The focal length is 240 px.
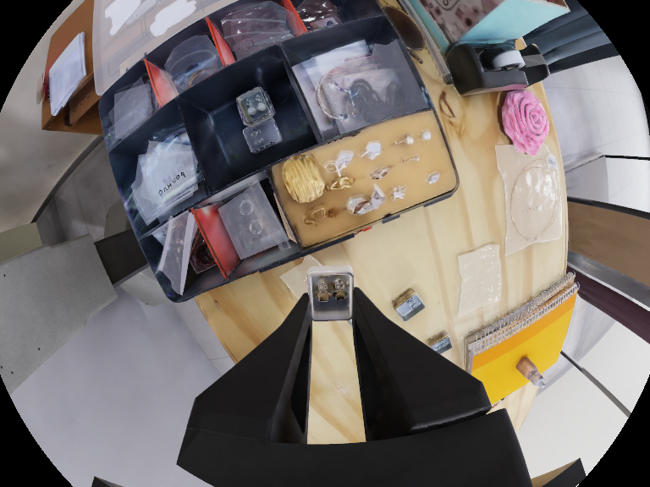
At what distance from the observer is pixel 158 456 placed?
0.602m

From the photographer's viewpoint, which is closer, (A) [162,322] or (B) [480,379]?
(B) [480,379]

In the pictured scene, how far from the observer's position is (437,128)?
0.124 metres

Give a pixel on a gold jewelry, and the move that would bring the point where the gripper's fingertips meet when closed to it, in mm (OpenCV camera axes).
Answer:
(311, 181), offset (-10, -61, 15)

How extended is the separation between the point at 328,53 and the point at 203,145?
0.106 meters

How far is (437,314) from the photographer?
0.216m

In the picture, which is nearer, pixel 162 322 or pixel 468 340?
pixel 468 340

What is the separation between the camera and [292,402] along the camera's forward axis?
3.23 inches

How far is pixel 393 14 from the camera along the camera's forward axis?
0.127 m

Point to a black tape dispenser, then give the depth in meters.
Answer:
(477, 68), 0.126 meters

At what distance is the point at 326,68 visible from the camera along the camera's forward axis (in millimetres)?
134

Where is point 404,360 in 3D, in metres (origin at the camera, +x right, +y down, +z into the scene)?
(0.019, 0.028, 0.051)

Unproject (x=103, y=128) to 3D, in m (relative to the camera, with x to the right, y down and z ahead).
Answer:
(-0.169, -0.088, 0.113)

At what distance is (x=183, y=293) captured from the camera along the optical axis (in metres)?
0.159

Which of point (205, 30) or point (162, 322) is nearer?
point (205, 30)

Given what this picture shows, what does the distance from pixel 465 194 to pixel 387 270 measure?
0.098 meters

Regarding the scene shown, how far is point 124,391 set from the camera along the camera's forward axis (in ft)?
2.153

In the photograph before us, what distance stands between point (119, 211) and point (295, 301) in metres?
0.950

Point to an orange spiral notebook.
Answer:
[537, 343]

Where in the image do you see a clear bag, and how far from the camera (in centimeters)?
(523, 227), 18.9 centimeters

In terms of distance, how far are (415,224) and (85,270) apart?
1.962ft
